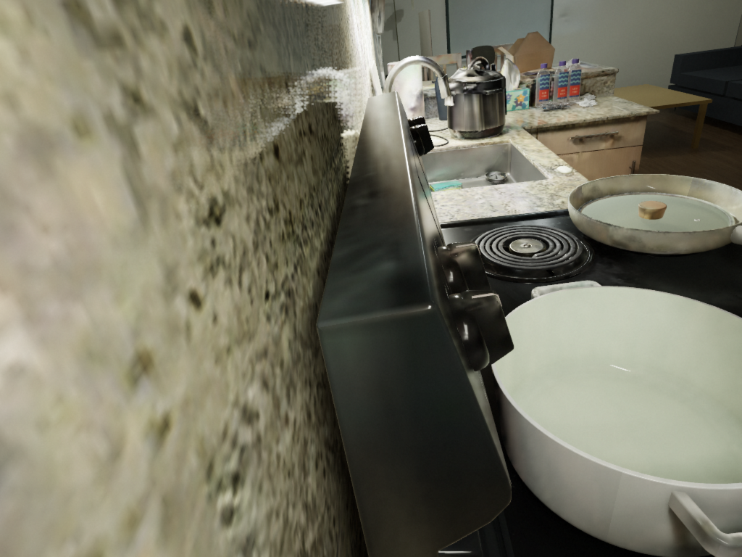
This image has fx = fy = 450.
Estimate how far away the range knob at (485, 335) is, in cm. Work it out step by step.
Physical size ≈ 5.0 cm
Opposite edges: (471, 290), (494, 363)
Apparent size = sqrt((494 - 471)^2 + (363 - 290)^2) = 77 px
Depth = focal length * physical size / apparent size = 450 * 5.0 / 77 = 29.2 cm
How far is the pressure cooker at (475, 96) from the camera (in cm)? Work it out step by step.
Physical size ≈ 31.6 cm
Opposite edges: (474, 58), (477, 139)
Apparent size = sqrt((477 - 474)^2 + (139 - 58)^2) = 81 px
Depth = focal length * physical size / apparent size = 450 * 31.6 / 81 = 175.6 cm
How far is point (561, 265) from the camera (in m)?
0.75
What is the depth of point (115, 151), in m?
0.13
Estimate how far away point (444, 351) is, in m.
0.22
